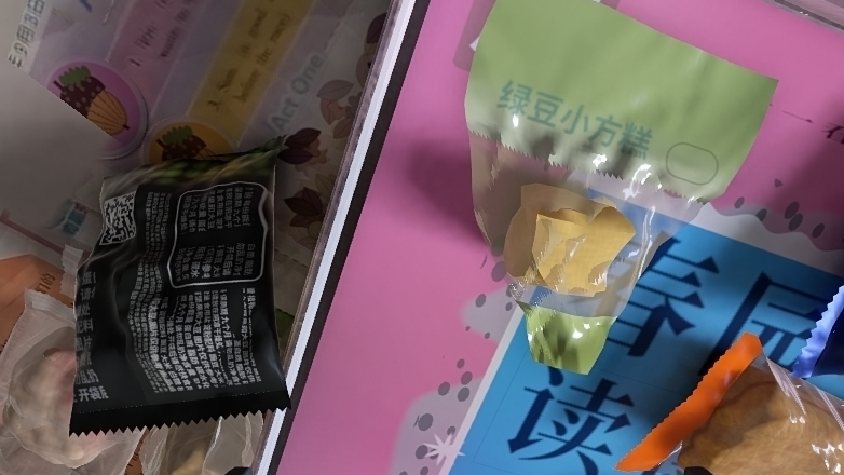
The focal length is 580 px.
> The black snack packet at 150,259: how wide?
~5.1 cm
